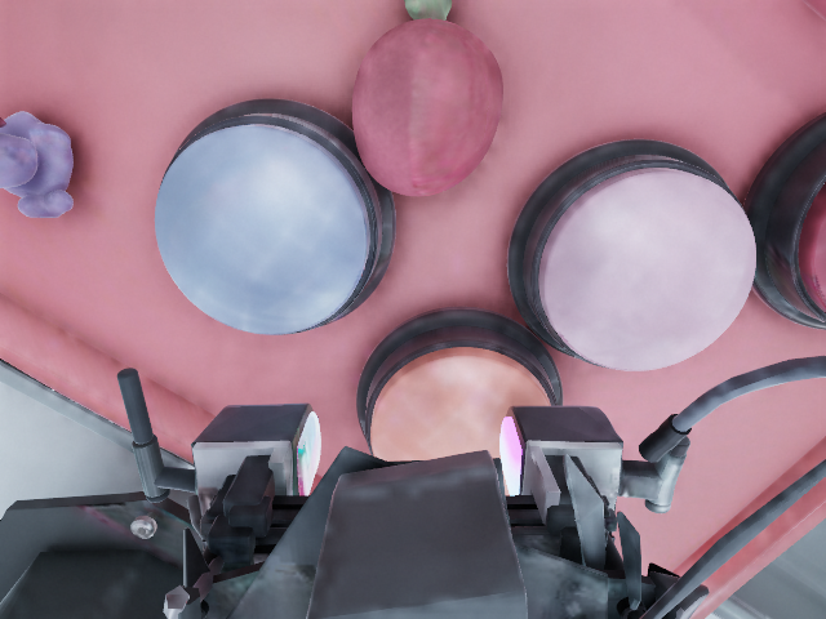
[INFO] gripper centering move for the blue button at <274, 255>: 0.045m left / 0.052m up
[INFO] the pink button at <636, 279> horizontal side vs hand: right
[INFO] sideways and up-down end effector shift to the purple toy animal: 0.130m left / 0.076m up
[INFO] claw alignment to the red plush vegetable: 0.003m right / 0.088m up
[INFO] side shift to align with the spot at <79, 540>: 0.138m left
[INFO] gripper aim correction toward the spot at <227, 195>: 0.058m left / 0.072m up
[INFO] lateral move to align with the spot at <27, 93>: 0.143m left
